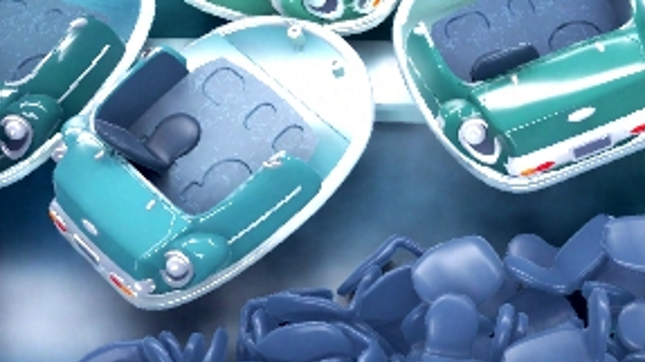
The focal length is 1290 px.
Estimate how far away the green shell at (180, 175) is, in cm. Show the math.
Actual size ≈ 19.4 cm
Edges: (88, 260), (336, 33)
Size in pixels = √((336 − 88)² + (260 − 33)²) = 336 px
Depth = focal length × actual size / size in pixels = 1290 × 19.4 / 336 = 74.5 cm
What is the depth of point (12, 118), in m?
0.74
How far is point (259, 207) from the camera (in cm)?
70.0
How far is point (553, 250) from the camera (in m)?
0.71
